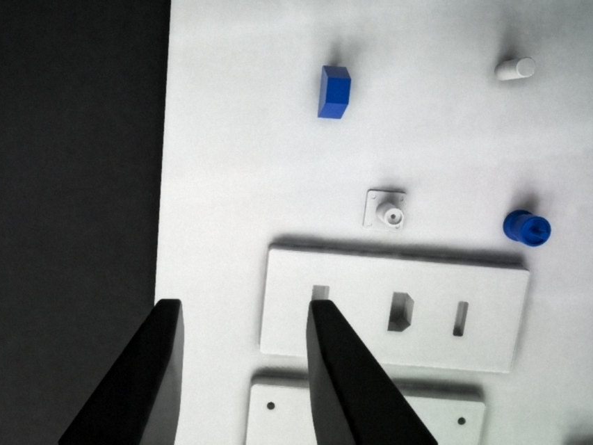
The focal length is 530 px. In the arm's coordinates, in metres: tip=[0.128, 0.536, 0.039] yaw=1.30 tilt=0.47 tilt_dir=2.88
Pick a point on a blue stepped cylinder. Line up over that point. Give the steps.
Blue stepped cylinder: pixel (534, 227)
Going straight down, the gripper lands at: (243, 203)
Offset right in the image: about 0.123 m
Offset up in the image: about -0.007 m
Image right, in the arm's axes = (cos(yaw), sin(yaw)) = (cos(1.30), sin(1.30)) = (0.267, 0.964)
Image up, in the arm's axes = (-sin(yaw), cos(yaw)) = (-0.964, 0.267)
Move = offset right * image right + offset up * image up = 0.123 * (0.267, 0.964) + (-0.007) * (-0.964, 0.267) = (0.040, 0.117) m
Goal = tip + move = (0.128, 0.536) + (0.040, 0.117) = (0.168, 0.653) m
Length of the move = sqrt(0.040^2 + 0.117^2) = 0.124 m
Lined up to begin with (within 0.02 m)? 0.124 >= 0.02, so no
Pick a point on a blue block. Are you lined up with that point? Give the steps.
Blue block: pixel (334, 85)
Going straight down, the gripper lands at: (243, 203)
Offset right in the image: about 0.035 m
Offset up in the image: about 0.050 m
Image right, in the arm's axes = (cos(yaw), sin(yaw)) = (cos(1.30), sin(1.30)) = (0.267, 0.964)
Image up, in the arm's axes = (-sin(yaw), cos(yaw)) = (-0.964, 0.267)
Move = offset right * image right + offset up * image up = 0.035 * (0.267, 0.964) + 0.050 * (-0.964, 0.267) = (-0.039, 0.047) m
Goal = tip + move = (0.128, 0.536) + (-0.039, 0.047) = (0.089, 0.583) m
Length of the move = sqrt((-0.039)^2 + 0.047^2) = 0.061 m
Lined up (within 0.02 m)? 0.061 >= 0.02, so no
